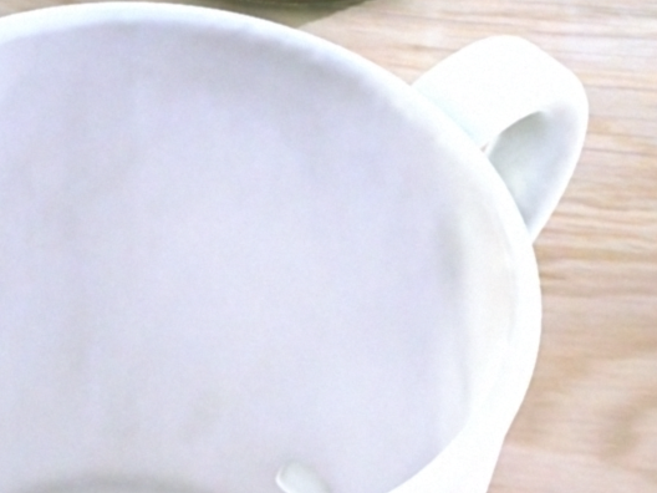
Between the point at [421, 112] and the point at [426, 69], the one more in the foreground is the point at [421, 112].
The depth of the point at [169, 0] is 481 mm.
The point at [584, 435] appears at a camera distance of 425 mm.
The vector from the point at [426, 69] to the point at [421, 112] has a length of 136 mm.
